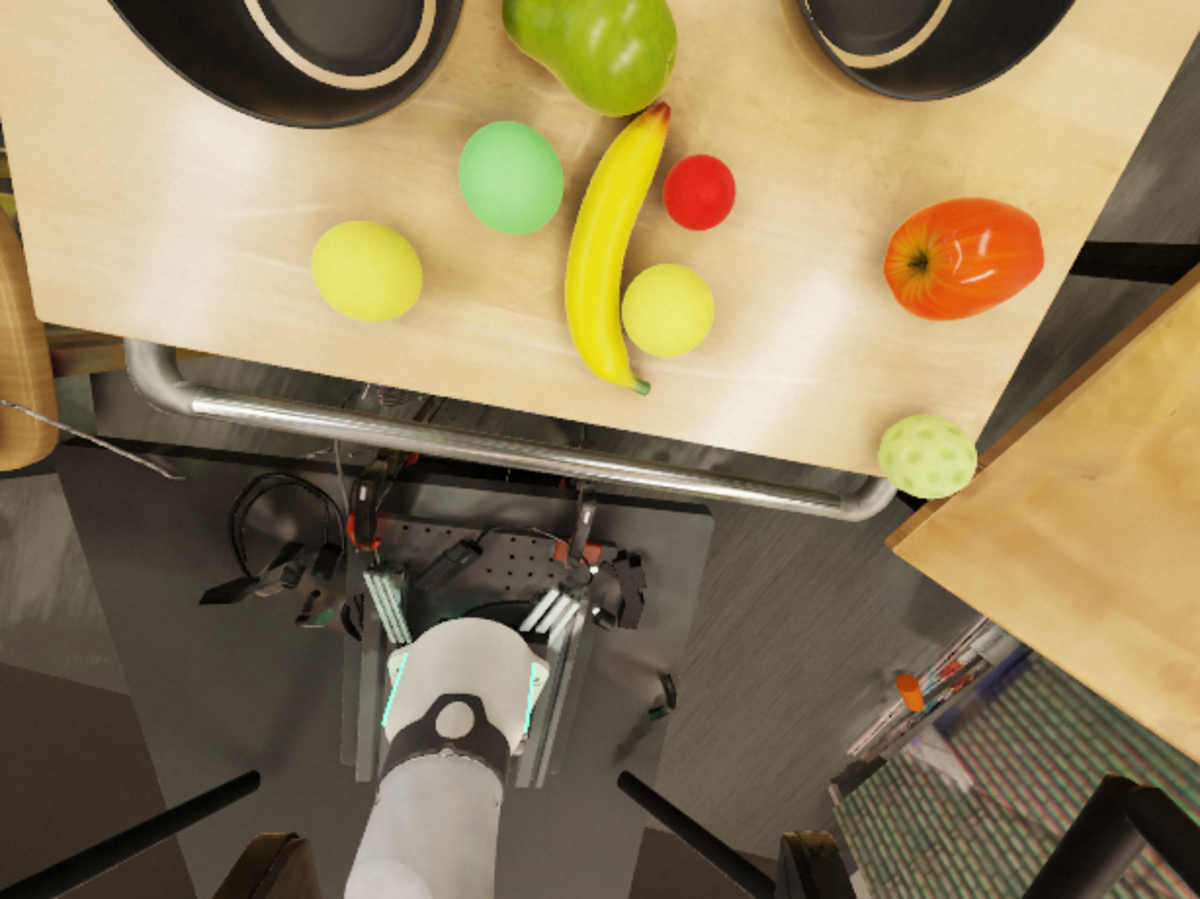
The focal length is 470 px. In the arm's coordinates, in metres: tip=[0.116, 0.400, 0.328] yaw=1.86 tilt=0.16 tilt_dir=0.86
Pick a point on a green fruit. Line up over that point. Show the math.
Green fruit: pixel (624, 61)
Spot straight below the gripper: (573, 369)
Gap right in the image: about 0.033 m
Gap up in the image: about 0.178 m
Image right, in the arm's axes = (cos(yaw), sin(yaw)) = (cos(1.86), sin(1.86)) = (-0.285, 0.958)
Image up, in the arm's axes = (-sin(yaw), cos(yaw)) = (-0.958, -0.285)
Move = gap right * image right + gap up * image up = 0.033 * (-0.285, 0.958) + 0.178 * (-0.958, -0.285) = (-0.180, -0.019) m
Goal = tip + move = (0.116, 0.400) + (-0.180, -0.019) = (-0.064, 0.381) m
Length of the move = sqrt((-0.180)^2 + (-0.019)^2) = 0.181 m
Lined up before the move (within 0.02 m)? 0.181 >= 0.02, so no
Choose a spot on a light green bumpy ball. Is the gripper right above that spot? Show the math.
Light green bumpy ball: pixel (927, 454)
Spot straight below the gripper: (573, 369)
Gap right in the image: about 0.256 m
Gap up in the image: about -0.055 m
Image right, in the arm's axes = (cos(yaw), sin(yaw)) = (cos(1.86), sin(1.86)) = (-0.285, 0.958)
Image up, in the arm's axes = (-sin(yaw), cos(yaw)) = (-0.958, -0.285)
Move = gap right * image right + gap up * image up = 0.256 * (-0.285, 0.958) + (-0.055) * (-0.958, -0.285) = (-0.020, 0.261) m
Goal = tip + move = (0.116, 0.400) + (-0.020, 0.261) = (0.096, 0.661) m
Length of the move = sqrt((-0.020)^2 + 0.261^2) = 0.262 m
Lined up (within 0.02 m)? 0.262 >= 0.02, so no
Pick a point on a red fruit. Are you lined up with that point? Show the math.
Red fruit: pixel (929, 276)
Spot straight below the gripper: (573, 369)
Gap right in the image: about 0.228 m
Gap up in the image: about 0.071 m
Image right, in the arm's axes = (cos(yaw), sin(yaw)) = (cos(1.86), sin(1.86)) = (-0.285, 0.958)
Image up, in the arm's axes = (-sin(yaw), cos(yaw)) = (-0.958, -0.285)
Move = gap right * image right + gap up * image up = 0.228 * (-0.285, 0.958) + 0.071 * (-0.958, -0.285) = (-0.133, 0.198) m
Goal = tip + move = (0.116, 0.400) + (-0.133, 0.198) = (-0.017, 0.598) m
Length of the move = sqrt((-0.133)^2 + 0.198^2) = 0.239 m
Lined up (within 0.02 m)? 0.239 >= 0.02, so no
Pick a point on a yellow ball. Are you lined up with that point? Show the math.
Yellow ball: pixel (391, 270)
Spot straight below the gripper: (573, 369)
Gap right in the image: about -0.101 m
Gap up in the image: about 0.078 m
Image right, in the arm's axes = (cos(yaw), sin(yaw)) = (cos(1.86), sin(1.86)) = (-0.285, 0.958)
Image up, in the arm's axes = (-sin(yaw), cos(yaw)) = (-0.958, -0.285)
Move = gap right * image right + gap up * image up = -0.101 * (-0.285, 0.958) + 0.078 * (-0.958, -0.285) = (-0.046, -0.119) m
Goal = tip + move = (0.116, 0.400) + (-0.046, -0.119) = (0.070, 0.281) m
Length of the move = sqrt((-0.046)^2 + (-0.119)^2) = 0.128 m
Lined up (within 0.02 m)? 0.128 >= 0.02, so no
